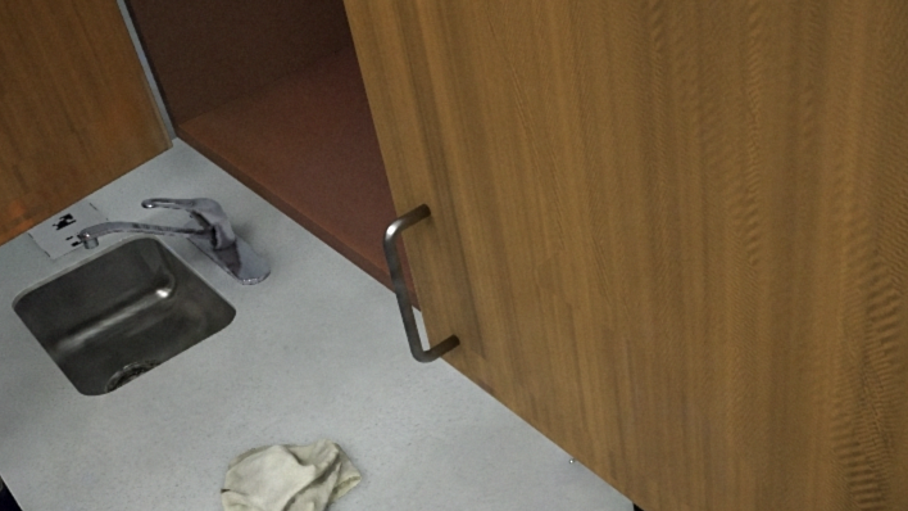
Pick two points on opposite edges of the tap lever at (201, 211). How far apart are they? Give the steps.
Real size ≈ 10.7 cm
Edge pixels: (161, 197), (226, 220)
Size in the image = √((226 - 161)² + (220 - 197)²) = 69 px
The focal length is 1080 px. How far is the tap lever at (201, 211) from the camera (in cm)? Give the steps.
Distance = focal length × real size / size in the image = 1080 × 10.7 / 69 = 167.5 cm
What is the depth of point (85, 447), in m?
1.50
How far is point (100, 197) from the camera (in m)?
2.03
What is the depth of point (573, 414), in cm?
62.7
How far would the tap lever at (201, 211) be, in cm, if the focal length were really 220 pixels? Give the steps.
Distance = focal length × real size / size in the image = 220 × 10.7 / 69 = 34.1 cm
